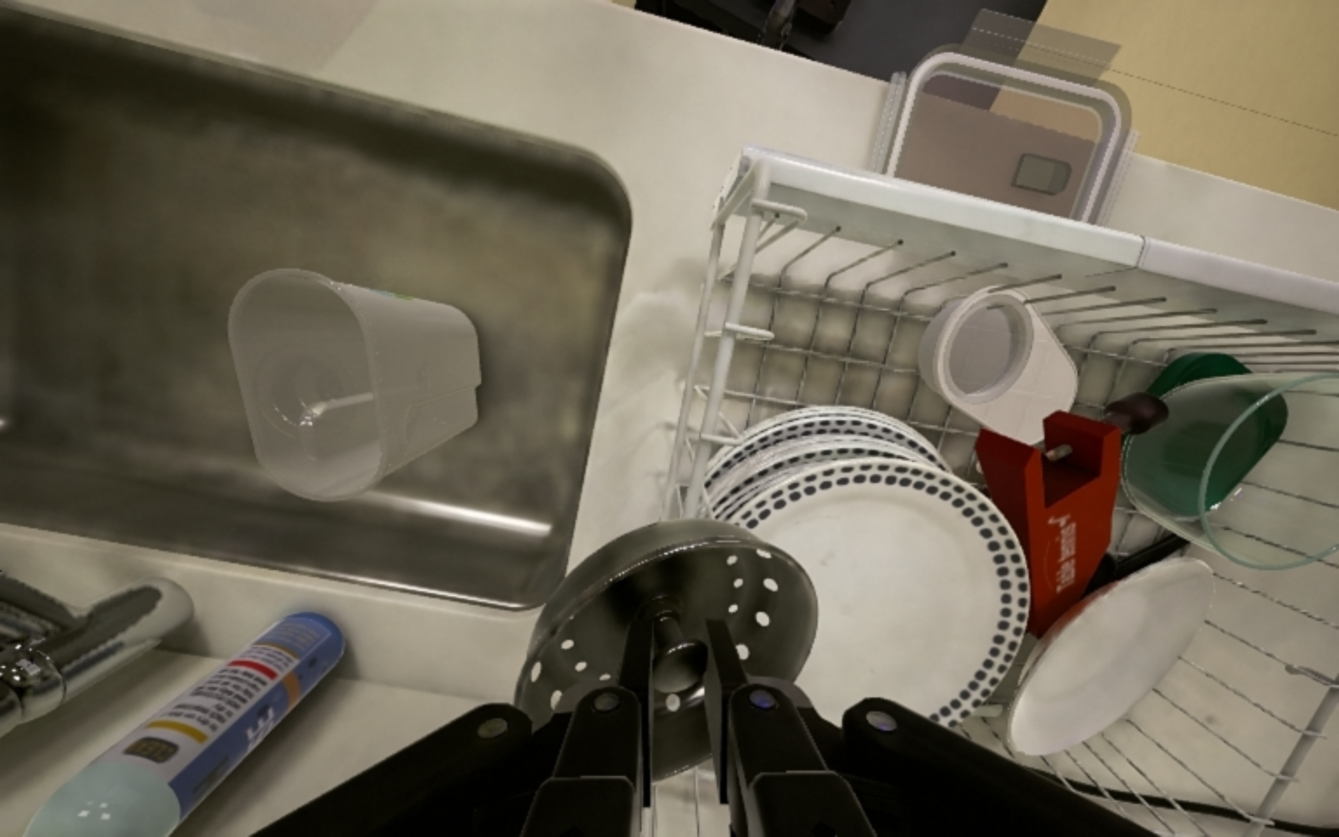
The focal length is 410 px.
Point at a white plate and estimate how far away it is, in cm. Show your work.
Location: (1174, 604)
Edges: (1013, 747), (1200, 559)
Size in the image = sqrt((1200 - 1013)**2 + (747 - 559)**2) = 265 px
Physical size ~ 22.8 cm
Depth = focal length * physical size / size in the image = 410 * 22.8 / 265 = 35.3 cm
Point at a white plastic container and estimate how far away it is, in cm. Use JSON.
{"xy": [985, 368], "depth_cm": 35.1}
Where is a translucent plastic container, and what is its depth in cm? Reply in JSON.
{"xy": [365, 419], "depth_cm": 39.1}
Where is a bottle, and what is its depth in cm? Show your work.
Location: (201, 722)
Edges: (162, 707), (219, 783)
Size in the image = sqrt((219 - 162)**2 + (783 - 707)**2) = 95 px
Physical size ~ 6.6 cm
Depth = focal length * physical size / size in the image = 410 * 6.6 / 95 = 28.5 cm
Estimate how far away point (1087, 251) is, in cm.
20.9
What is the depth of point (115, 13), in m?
0.288
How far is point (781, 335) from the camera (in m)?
0.348
